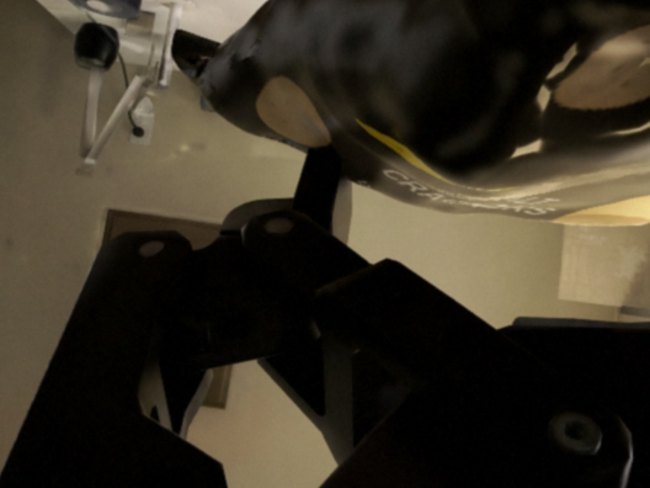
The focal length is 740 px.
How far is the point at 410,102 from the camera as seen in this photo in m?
0.076

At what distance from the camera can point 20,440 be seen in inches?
3.23

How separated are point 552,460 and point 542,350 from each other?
0.97 inches

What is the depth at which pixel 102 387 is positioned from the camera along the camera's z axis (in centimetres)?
8.8

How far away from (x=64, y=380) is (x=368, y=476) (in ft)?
0.123

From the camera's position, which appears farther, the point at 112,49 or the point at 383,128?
the point at 112,49

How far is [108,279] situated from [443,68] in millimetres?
60

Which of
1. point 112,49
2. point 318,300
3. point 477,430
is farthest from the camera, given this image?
point 112,49

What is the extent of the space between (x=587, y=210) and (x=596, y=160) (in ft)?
0.182

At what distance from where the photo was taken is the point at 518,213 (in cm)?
13.7

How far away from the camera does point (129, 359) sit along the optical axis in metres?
0.092

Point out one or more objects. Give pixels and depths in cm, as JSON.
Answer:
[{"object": "desk lamp", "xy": [90, 48], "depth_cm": 176.7}, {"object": "round speaker", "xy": [124, 1], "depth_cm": 167.4}]

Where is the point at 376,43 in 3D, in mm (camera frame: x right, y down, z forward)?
(6, -23, 82)

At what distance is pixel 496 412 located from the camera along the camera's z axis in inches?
2.98

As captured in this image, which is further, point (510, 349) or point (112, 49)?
point (112, 49)

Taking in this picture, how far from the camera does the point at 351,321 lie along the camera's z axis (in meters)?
0.093

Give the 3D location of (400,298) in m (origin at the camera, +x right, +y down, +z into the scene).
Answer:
(0.010, 0.007, 0.093)

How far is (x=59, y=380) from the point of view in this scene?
0.293 ft
